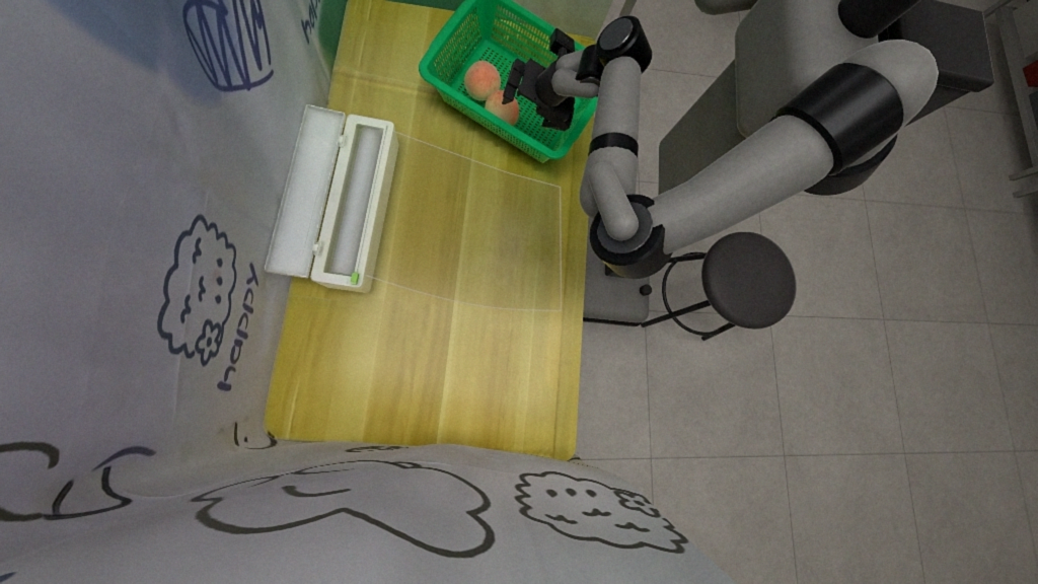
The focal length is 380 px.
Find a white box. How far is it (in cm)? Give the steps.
Pixel: (295, 249)
Opposite edges: (316, 282), (350, 114)
Size in the image = √((350 - 316)² + (282 - 114)²) = 171 px
Physical size ≈ 34.6 cm
Distance = focal length × physical size / size in the image = 380 × 34.6 / 171 = 76.9 cm
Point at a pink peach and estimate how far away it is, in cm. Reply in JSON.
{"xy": [479, 78], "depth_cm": 82.2}
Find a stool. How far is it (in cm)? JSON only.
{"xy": [761, 296], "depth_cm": 122.2}
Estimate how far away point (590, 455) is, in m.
1.515
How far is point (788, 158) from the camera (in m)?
0.368
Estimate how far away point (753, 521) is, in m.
1.560
